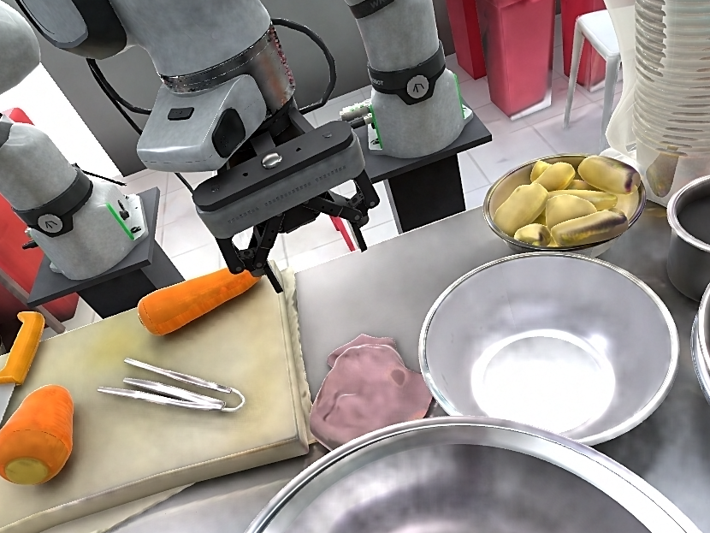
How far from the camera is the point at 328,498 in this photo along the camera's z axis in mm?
378

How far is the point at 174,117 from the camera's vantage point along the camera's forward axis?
1.197 ft

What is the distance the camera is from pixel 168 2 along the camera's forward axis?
12.99 inches

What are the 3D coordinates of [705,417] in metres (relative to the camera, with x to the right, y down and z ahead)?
(0.322, 0.139, 0.459)

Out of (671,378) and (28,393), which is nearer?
(671,378)

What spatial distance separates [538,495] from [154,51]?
0.39 m

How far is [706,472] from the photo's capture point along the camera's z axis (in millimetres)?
425

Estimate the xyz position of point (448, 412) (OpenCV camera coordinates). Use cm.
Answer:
(8.3, 13.1, 44.9)

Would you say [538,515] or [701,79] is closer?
[538,515]

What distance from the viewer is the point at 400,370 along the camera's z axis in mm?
568

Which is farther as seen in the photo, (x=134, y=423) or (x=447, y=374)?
(x=134, y=423)

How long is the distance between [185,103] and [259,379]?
33.1 cm

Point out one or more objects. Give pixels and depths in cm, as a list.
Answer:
- orange carrot (210, 288): 68.1 cm
- white stool (600, 36): 186.6 cm

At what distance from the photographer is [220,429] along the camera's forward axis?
0.56 metres

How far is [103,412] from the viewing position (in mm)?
629

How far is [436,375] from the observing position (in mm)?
505

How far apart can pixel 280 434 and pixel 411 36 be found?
0.58m

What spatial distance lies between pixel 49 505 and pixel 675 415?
0.65 metres
